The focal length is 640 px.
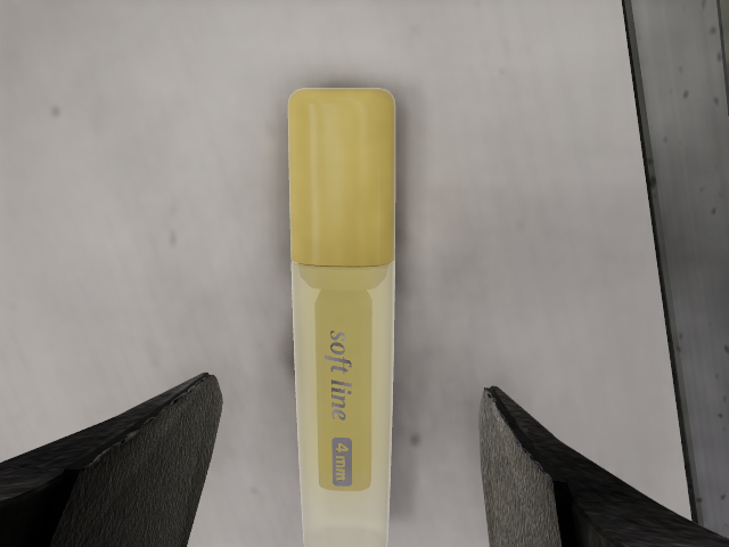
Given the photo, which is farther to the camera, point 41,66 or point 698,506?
point 698,506

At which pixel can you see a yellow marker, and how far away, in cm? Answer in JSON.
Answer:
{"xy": [359, 331], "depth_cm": 15.1}

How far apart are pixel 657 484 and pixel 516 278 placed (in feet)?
0.242

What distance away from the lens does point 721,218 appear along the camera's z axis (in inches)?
6.66

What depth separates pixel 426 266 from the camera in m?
0.164

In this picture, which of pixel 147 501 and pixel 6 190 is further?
pixel 6 190

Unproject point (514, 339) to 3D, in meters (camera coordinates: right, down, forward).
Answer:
(0.039, 0.017, 0.168)

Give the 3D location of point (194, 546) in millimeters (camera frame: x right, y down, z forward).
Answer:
(-51, 82, 193)

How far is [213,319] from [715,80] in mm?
142

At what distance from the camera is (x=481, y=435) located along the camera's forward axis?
14.2 cm

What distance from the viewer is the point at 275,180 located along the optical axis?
159 millimetres

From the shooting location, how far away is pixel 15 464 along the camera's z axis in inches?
3.45

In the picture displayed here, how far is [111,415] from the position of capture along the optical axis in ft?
0.595

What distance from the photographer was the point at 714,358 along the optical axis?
7.12 inches

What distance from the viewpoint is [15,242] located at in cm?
16.7

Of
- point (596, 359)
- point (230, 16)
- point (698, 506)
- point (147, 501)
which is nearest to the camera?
point (147, 501)

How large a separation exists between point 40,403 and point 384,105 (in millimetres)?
128

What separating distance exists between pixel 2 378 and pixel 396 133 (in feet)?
0.422
